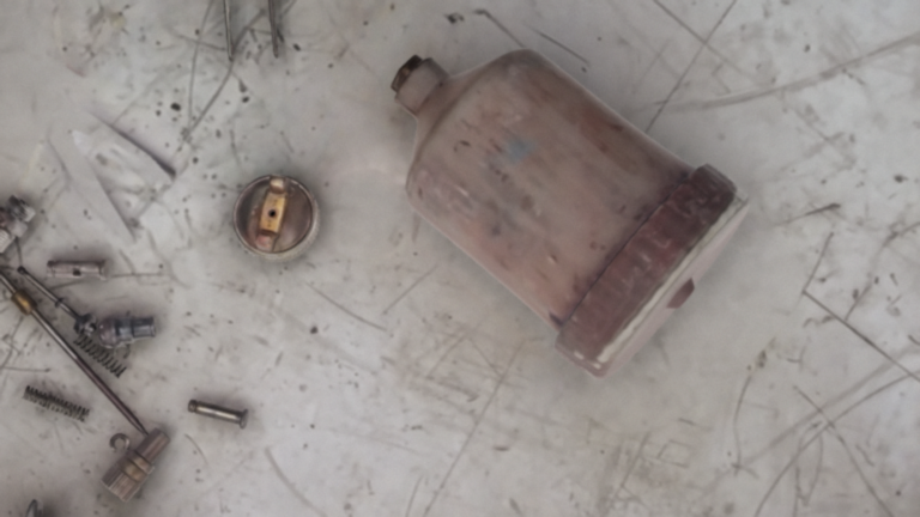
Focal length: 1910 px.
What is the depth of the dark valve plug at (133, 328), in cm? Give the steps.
Physical span ~ 2.4 cm
Endpoints: (98, 334), (155, 326)
Span in the image = sqrt((155 - 98)**2 + (334 - 326)**2) = 58 px
Distance = focal length * physical span / span in the image = 1910 * 2.4 / 58 = 79.0 cm
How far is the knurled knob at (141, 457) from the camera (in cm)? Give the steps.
Physical span ~ 3.2 cm
Endpoints: (112, 492), (162, 432)
Span in the image = sqrt((162 - 112)**2 + (492 - 432)**2) = 78 px
Distance = focal length * physical span / span in the image = 1910 * 3.2 / 78 = 78.4 cm
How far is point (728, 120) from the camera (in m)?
0.825
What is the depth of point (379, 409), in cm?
81.0
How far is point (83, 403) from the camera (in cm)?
81.1
